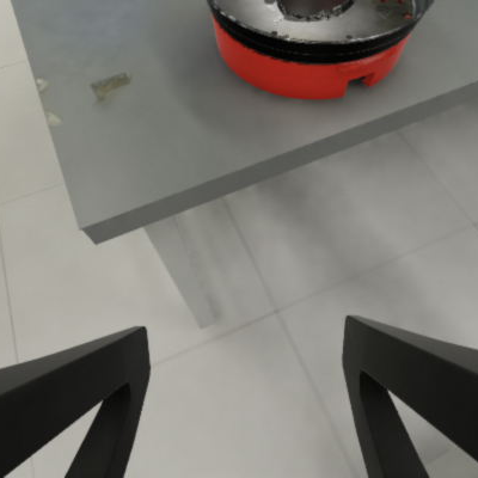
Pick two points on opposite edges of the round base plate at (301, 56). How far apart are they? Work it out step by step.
Actual size ≈ 18.8 cm
Opposite edges: (218, 49), (402, 49)
Apparent size = 402 − 218 = 184 px
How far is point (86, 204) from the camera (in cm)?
32.9
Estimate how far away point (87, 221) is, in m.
0.32
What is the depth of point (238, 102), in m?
0.39
